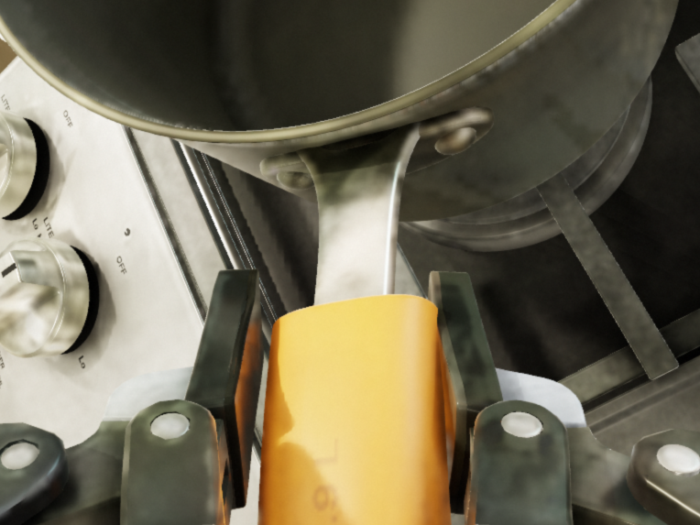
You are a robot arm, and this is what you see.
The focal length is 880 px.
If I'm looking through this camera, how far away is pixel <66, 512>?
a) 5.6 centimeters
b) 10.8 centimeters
b) 10.8 centimeters
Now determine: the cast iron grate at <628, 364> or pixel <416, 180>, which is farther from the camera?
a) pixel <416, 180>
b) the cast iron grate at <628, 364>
b) the cast iron grate at <628, 364>
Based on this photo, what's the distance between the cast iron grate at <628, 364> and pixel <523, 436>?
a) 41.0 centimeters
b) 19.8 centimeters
b) 19.8 centimeters
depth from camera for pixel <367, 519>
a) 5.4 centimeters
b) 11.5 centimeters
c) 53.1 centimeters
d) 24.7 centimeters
b) 11.5 centimeters
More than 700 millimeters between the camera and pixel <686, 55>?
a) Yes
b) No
b) No
